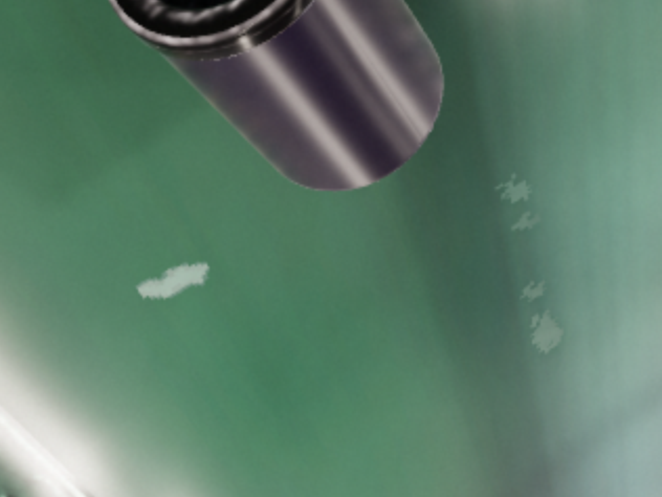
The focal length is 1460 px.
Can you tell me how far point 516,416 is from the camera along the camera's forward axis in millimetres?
809

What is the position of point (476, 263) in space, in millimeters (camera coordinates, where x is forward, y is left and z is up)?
(646, -64, -6)

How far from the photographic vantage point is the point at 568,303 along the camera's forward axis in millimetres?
730

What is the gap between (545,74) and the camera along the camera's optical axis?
55.8cm

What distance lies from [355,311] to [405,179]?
0.08 metres

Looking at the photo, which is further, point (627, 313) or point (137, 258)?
point (627, 313)

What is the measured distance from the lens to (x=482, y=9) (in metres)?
0.50

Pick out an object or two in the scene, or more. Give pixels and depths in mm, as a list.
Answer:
- metallic grey cylinder (317, 51): 368 mm

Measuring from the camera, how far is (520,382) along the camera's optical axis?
2.545ft

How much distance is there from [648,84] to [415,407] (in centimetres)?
21.1

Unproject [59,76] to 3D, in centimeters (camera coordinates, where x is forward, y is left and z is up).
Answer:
(42.0, 7.9, 5.0)

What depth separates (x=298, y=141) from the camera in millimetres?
403

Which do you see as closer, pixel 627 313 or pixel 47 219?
pixel 47 219

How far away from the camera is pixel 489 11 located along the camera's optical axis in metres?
0.51

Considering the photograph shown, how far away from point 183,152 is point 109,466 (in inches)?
7.41

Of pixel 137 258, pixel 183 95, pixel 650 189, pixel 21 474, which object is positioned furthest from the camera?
pixel 650 189

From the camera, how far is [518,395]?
78.8cm

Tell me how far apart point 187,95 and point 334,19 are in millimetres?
102
